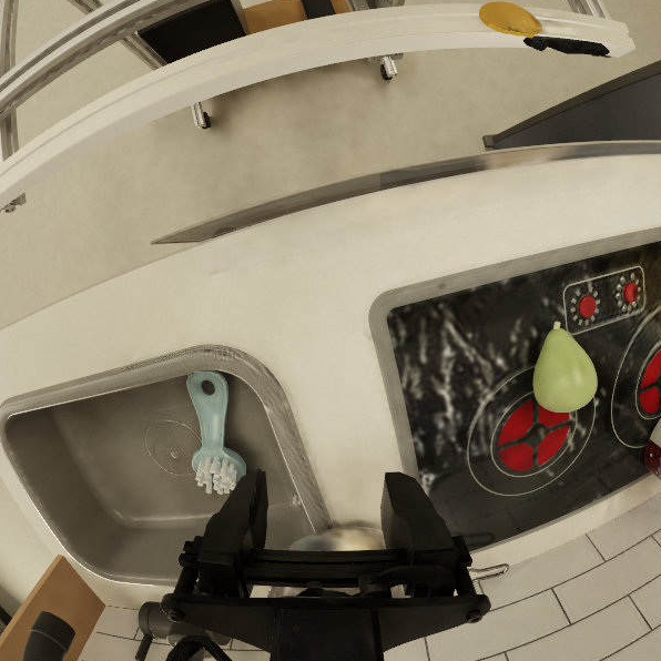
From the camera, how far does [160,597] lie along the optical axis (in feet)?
0.773

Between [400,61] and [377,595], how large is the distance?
97.1 cm

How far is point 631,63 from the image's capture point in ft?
2.161

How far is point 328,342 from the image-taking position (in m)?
0.177

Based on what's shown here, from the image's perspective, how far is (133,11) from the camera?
0.127m

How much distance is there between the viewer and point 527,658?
14.3 centimetres

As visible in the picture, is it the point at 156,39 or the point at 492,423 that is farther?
the point at 156,39

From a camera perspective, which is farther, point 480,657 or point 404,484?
point 480,657

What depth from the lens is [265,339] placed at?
17.7cm

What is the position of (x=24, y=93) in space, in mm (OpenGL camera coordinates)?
(-201, 157, -145)

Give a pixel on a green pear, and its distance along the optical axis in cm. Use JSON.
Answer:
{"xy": [567, 377], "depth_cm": 14.5}

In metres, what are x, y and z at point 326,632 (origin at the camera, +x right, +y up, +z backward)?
(-0.001, -0.077, -0.072)

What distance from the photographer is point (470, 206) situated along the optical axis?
0.161 metres

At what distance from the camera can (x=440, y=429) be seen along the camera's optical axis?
0.607 ft

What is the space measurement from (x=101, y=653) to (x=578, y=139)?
0.925 m

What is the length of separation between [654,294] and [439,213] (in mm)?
155

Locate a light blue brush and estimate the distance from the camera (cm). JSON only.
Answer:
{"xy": [206, 458], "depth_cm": 25.0}

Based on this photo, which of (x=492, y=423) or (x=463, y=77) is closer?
(x=492, y=423)

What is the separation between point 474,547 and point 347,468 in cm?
11.6

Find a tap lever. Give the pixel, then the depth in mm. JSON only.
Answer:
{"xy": [148, 639], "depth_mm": 184}
